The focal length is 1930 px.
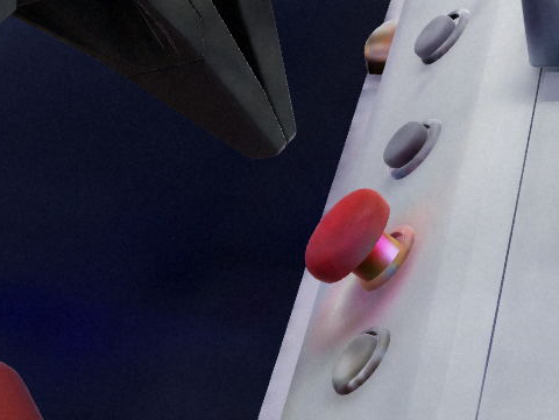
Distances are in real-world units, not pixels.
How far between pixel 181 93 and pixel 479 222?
0.090 m

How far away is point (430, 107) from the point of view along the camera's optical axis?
1.825ft

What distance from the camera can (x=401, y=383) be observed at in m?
0.457

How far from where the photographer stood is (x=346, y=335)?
50.2 cm

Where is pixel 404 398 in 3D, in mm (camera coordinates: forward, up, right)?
(451, -44, 29)

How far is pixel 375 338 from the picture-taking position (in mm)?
481

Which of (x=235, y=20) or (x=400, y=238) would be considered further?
(x=400, y=238)

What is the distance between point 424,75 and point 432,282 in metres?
0.115

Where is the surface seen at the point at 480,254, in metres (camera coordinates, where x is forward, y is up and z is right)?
(0.476, -0.011, 0.049)

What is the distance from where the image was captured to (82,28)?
43.5 centimetres

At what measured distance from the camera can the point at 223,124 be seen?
1.463ft

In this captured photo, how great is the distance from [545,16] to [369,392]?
0.390 ft

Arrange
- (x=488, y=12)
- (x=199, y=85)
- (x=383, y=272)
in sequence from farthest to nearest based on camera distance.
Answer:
(x=488, y=12), (x=383, y=272), (x=199, y=85)

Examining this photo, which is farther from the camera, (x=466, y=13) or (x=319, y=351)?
(x=466, y=13)

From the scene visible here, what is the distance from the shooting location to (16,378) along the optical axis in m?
0.884

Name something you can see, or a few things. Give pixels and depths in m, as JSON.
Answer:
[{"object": "red stop button", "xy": [334, 237], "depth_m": 0.497}, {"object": "grey button", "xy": [436, 35], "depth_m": 0.576}]

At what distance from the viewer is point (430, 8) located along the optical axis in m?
0.613

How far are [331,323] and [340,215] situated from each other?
0.031 meters
